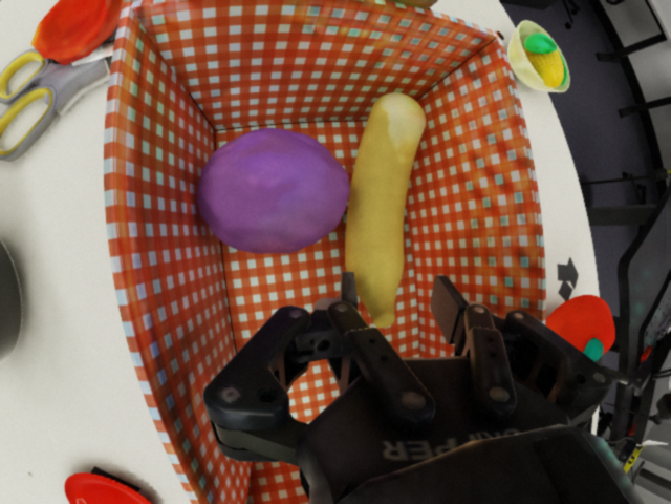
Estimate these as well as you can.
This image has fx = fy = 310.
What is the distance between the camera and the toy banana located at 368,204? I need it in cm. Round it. 17 cm, roughly.
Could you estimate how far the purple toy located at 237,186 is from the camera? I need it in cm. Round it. Estimated at 13 cm.
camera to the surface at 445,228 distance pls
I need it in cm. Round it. 18 cm.
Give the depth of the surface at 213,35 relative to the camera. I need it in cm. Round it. Approximately 10 cm.
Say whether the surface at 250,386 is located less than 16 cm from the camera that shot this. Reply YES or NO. YES
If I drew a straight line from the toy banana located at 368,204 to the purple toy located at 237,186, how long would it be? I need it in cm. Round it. That's roughly 8 cm.
